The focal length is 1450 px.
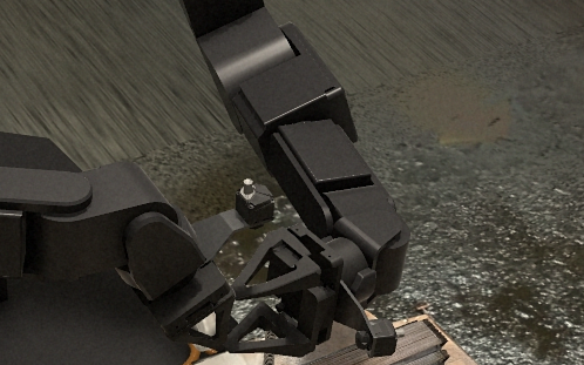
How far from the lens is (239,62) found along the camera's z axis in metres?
1.574

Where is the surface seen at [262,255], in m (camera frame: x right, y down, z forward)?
(-0.027, 0.065, 1.300)

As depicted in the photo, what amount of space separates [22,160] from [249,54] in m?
0.682

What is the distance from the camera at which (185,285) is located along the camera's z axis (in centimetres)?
119.2

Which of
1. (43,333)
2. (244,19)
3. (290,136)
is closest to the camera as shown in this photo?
(290,136)

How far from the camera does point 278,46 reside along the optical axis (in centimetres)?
157.9

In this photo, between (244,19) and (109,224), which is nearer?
(109,224)

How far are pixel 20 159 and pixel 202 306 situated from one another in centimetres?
101.7

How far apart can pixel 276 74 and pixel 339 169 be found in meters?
0.156

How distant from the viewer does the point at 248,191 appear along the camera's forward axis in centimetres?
120.8

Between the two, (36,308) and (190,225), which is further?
(36,308)

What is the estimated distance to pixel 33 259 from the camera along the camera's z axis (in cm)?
111.7

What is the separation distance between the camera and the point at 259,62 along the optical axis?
5.164ft

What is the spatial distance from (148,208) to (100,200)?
0.037 metres

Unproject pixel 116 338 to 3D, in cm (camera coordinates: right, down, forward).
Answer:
(-22.7, 20.2, 187.3)

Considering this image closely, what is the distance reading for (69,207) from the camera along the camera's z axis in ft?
3.563

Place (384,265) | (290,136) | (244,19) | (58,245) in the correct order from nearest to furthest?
(58,245) < (384,265) < (290,136) < (244,19)

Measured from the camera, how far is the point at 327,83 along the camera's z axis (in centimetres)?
151.7

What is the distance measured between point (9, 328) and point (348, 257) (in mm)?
685

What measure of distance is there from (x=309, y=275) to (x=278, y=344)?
0.272ft

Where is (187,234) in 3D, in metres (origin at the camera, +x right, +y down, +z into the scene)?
(-0.083, 0.041, 1.148)

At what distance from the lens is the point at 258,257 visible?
1.298m

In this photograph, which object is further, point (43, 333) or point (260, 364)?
point (43, 333)
